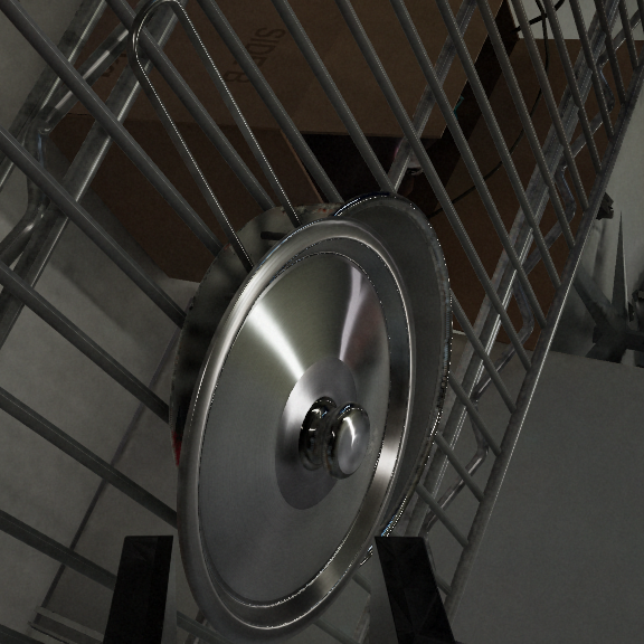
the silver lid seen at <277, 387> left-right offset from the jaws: right by 0.003 m
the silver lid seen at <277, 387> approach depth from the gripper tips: 0.068 m
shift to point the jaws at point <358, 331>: right by 0.023 m / up by 0.012 m
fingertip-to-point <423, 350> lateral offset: right by 0.047 m
